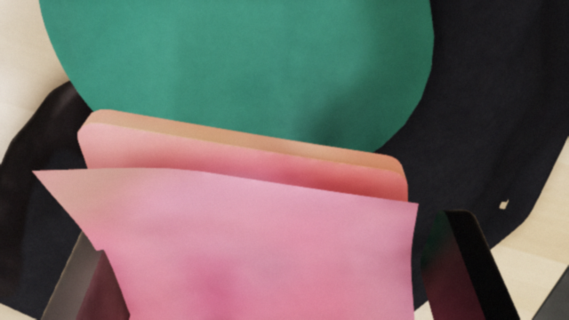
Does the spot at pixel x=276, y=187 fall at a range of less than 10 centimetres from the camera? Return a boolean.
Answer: True
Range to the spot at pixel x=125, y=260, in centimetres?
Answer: 7.8
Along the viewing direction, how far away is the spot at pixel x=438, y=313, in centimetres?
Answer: 8.5
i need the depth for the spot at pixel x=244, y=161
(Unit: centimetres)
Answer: 6.9
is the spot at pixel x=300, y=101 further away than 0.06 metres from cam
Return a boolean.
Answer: True
